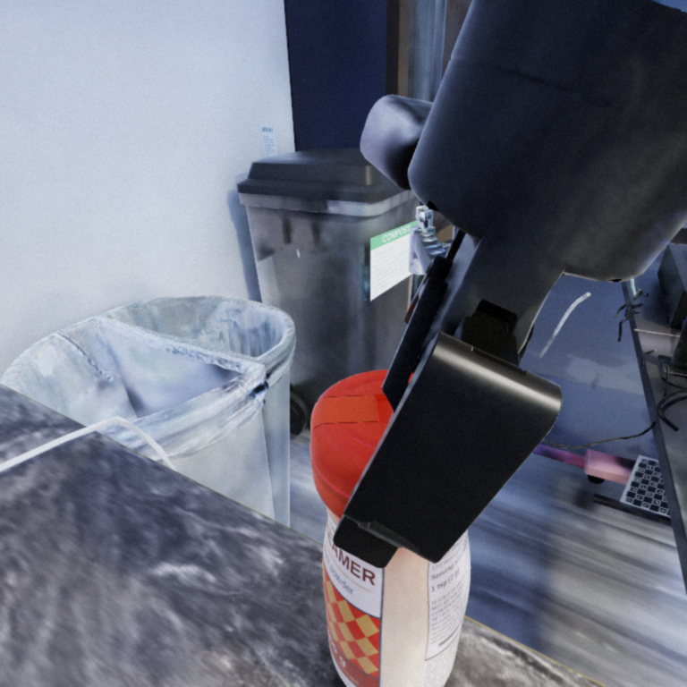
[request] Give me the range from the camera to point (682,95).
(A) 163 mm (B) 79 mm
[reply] B
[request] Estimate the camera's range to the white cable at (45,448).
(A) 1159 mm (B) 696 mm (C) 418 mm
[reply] C
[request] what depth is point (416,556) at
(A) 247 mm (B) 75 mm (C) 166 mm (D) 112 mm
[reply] C
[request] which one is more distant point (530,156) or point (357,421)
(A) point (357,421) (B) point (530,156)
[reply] A
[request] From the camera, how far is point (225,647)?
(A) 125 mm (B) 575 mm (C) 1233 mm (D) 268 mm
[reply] D
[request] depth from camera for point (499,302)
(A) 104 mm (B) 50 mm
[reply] A
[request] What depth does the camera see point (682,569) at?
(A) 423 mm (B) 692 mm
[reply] A
